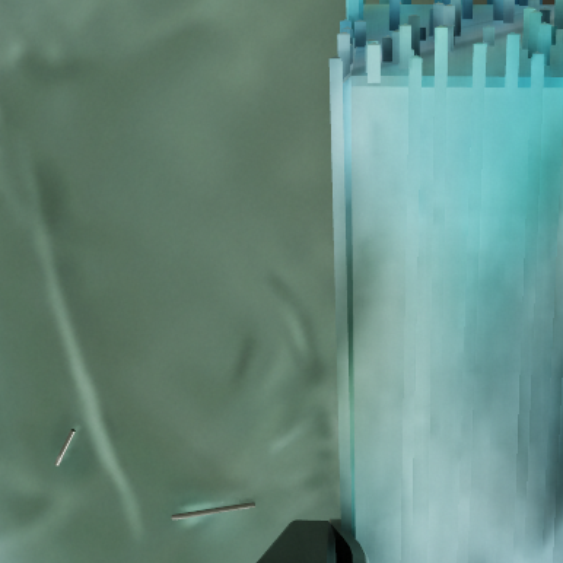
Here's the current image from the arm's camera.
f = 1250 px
Tell me: the spot at pixel 191,70 or the spot at pixel 15,473, which is nearer the camera?
The spot at pixel 191,70.
What is the depth separation between the spot at pixel 498,232 and the spot at pixel 298,98, the farther of the two?
3.8 inches.
Camera-to-spot at pixel 324,363 range?
7.9 inches.
Can you tell how far the spot at pixel 18,18 is from the camera?
7.4 inches.
Can you measure the spot at pixel 511,552 to the spot at pixel 298,98?
3.9 inches.
Distance of the spot at pixel 15,473 relative to the spot at pixel 324,363?
2.2 inches.
The spot at pixel 511,552: less than 9.1 inches from camera? Write 1 for yes and 0 for no.
1
